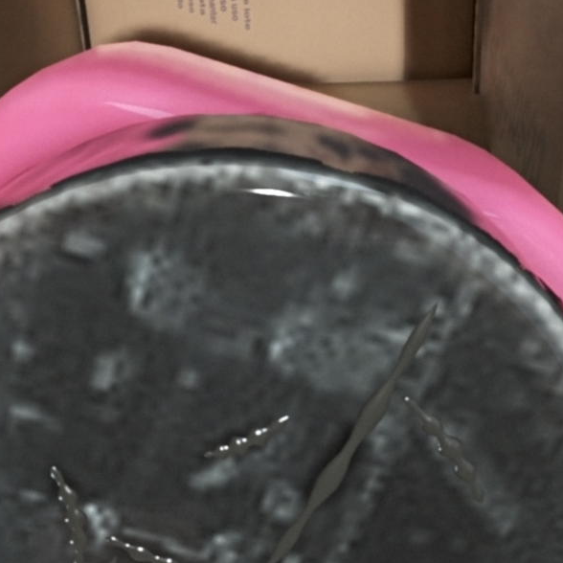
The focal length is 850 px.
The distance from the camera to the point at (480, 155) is 4.9 inches.
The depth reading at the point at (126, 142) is 3.5 inches.
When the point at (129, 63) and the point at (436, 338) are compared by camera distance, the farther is the point at (129, 63).
